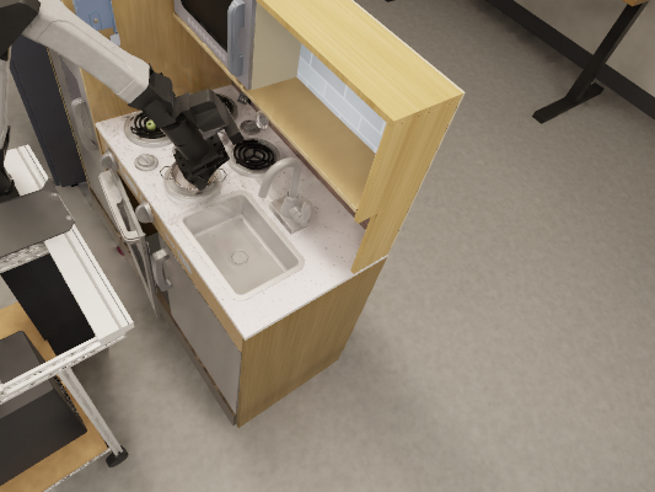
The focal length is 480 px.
How far back from the lens is the oven door @ (134, 240)?
Answer:
1190 mm
Point (505, 408) vs the cabinet door @ (226, 356), which is nearer the lens?
Answer:
the cabinet door @ (226, 356)
Estimate the distance from the camera to point (37, 333).
Answer:
1324 mm
